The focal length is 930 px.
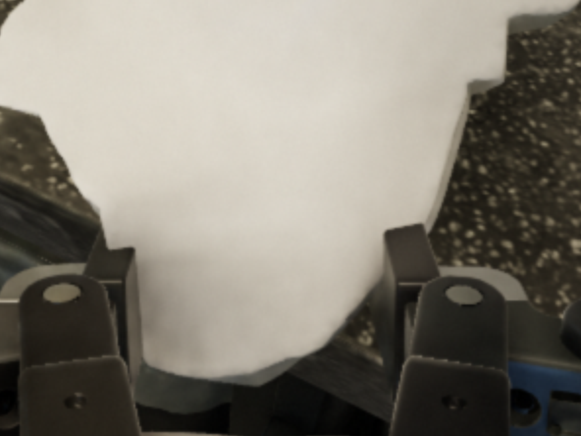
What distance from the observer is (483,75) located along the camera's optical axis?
152 millimetres

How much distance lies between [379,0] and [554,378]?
61mm

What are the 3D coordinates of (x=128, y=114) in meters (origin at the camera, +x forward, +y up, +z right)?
(0.145, 0.016, -0.026)

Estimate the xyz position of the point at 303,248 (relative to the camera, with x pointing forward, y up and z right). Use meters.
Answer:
(0.146, -0.005, 0.002)

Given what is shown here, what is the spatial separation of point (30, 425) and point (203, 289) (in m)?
0.06

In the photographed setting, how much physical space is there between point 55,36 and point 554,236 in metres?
0.15

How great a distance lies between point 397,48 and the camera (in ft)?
0.47

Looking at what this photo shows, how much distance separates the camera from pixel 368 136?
0.480ft

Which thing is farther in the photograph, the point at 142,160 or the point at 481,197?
the point at 481,197

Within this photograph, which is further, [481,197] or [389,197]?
[481,197]

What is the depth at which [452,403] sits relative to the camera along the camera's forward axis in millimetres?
99

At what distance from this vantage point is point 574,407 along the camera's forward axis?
0.12 meters

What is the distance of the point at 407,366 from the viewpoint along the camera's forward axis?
0.10m

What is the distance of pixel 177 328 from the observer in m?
0.15

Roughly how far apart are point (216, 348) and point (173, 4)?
0.06 metres

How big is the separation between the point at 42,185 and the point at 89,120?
0.10 meters

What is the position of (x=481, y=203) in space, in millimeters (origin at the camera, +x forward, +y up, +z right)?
(251, 4, 51)

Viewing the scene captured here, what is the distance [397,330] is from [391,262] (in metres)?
0.01

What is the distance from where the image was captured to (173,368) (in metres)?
0.16

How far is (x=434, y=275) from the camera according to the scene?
0.14m
